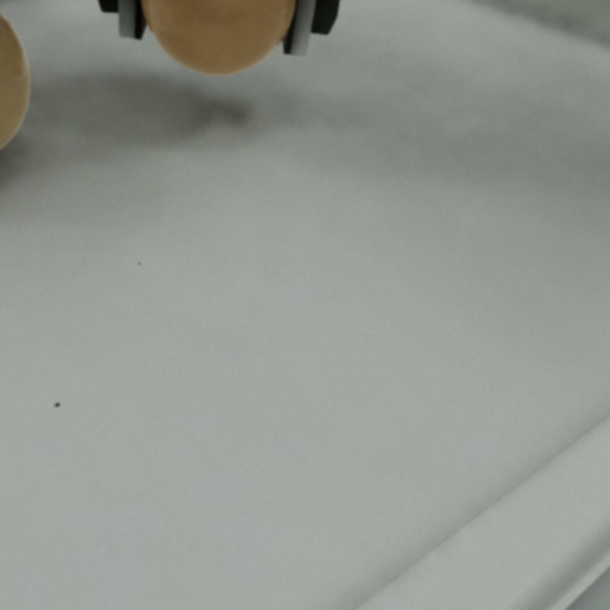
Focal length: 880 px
Which has the larger depth value, point column 145, row 245 or point column 106, row 493?
Answer:
point column 145, row 245
Checking: how far is point column 50, row 217 from my camera right now (centimetres)? Leave out the unit.
Answer:
20.2
Distance of point column 320, row 477 from the lens (centimetres)? Leave out the unit.
Answer:
14.4
Estimate depth: point column 349, row 381. In centimetres, please. Leave out the unit.
Answer:
16.6
is the camera less than 50 centimeters away from point column 388, row 139
Answer:
yes
How far back from the lens is point column 239, row 393 (centimetres)? Leave out the unit.
Answer:
15.8
